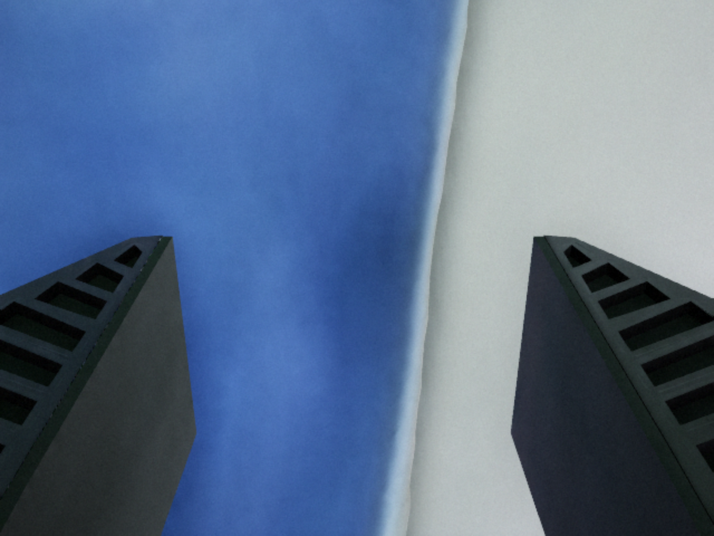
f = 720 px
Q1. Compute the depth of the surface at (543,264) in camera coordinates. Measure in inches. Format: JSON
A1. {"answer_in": 2.9}

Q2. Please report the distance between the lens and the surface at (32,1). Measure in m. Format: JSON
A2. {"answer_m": 0.108}

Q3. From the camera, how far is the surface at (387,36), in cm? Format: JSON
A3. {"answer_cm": 10.8}

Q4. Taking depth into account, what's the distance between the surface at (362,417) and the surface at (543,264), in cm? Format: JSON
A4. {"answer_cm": 5.4}

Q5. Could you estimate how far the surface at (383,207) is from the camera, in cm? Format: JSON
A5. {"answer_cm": 11.2}

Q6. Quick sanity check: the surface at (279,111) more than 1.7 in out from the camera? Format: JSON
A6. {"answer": true}

